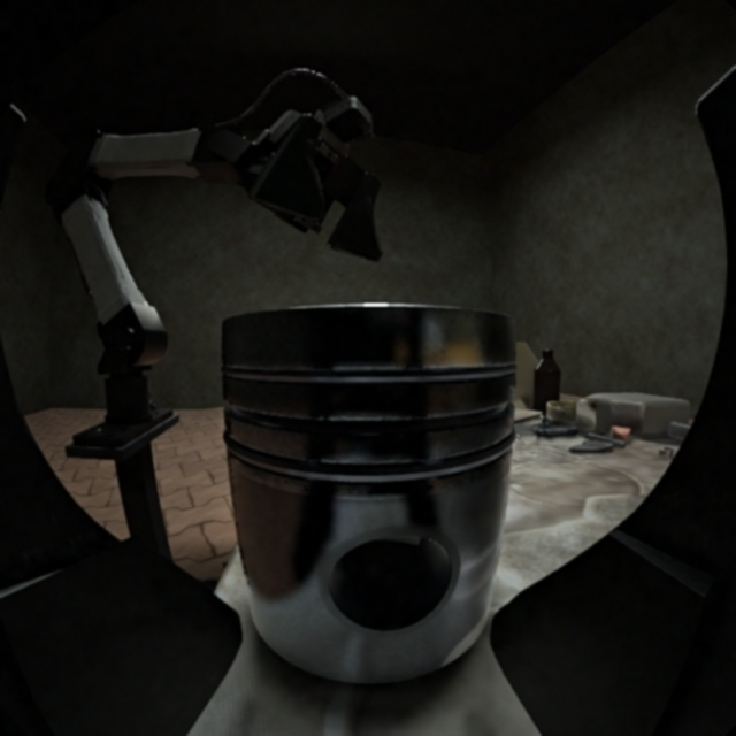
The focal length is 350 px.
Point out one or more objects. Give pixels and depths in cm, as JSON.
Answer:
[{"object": "silver piston", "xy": [378, 405], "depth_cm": 7.8}, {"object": "black bracket", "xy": [538, 429], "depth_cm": 38.7}, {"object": "brown bottle", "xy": [547, 385], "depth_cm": 51.6}]

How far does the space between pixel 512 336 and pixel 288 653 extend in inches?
5.04

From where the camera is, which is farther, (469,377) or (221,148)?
(221,148)

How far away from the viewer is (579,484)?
0.780 feet

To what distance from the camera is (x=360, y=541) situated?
0.08 metres

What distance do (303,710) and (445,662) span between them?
0.165 ft

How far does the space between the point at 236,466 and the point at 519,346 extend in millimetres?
615

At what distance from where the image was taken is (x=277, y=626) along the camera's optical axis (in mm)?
92

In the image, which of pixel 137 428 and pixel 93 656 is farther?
pixel 137 428

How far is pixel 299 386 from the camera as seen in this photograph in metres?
0.08

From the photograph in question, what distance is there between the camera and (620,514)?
0.18 meters

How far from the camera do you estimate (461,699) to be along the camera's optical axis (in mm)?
73

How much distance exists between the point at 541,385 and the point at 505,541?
41.0 cm

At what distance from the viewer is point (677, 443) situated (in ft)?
0.97

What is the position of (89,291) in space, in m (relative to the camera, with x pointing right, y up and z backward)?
(-0.375, 0.103, -0.365)

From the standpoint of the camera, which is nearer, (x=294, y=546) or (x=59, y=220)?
(x=294, y=546)

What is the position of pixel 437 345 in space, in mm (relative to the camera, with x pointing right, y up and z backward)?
(16, 5, -79)

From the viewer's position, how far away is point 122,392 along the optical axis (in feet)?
1.18
